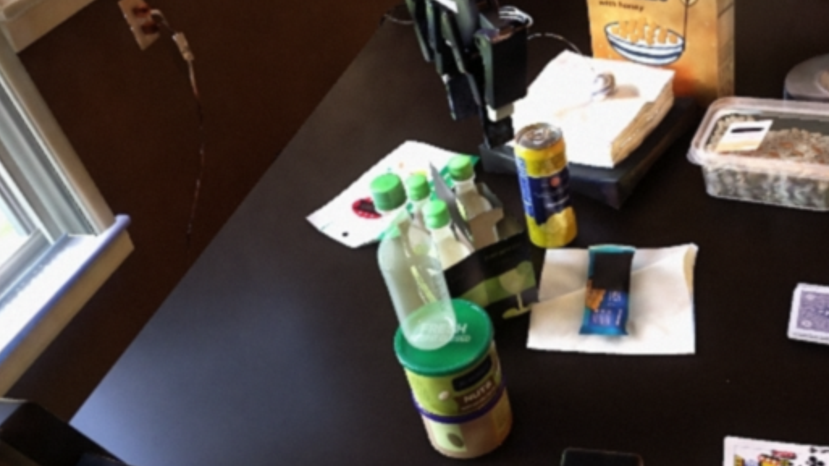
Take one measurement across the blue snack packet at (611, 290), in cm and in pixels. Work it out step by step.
True span ≈ 4.5 cm
Edge pixels: (586, 288), (629, 292)
Apparent span = √((629 - 586)² + (292 - 288)²) = 43 px
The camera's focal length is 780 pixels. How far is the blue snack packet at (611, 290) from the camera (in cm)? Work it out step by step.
Depth = focal length · true span / apparent span = 780 · 4.5 / 43 = 81.6 cm
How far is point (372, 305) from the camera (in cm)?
92.1
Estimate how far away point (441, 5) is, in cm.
52.8
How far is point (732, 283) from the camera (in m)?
0.825
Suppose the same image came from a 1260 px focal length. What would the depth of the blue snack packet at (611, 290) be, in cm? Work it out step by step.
Depth = focal length · true span / apparent span = 1260 · 4.5 / 43 = 131.9 cm
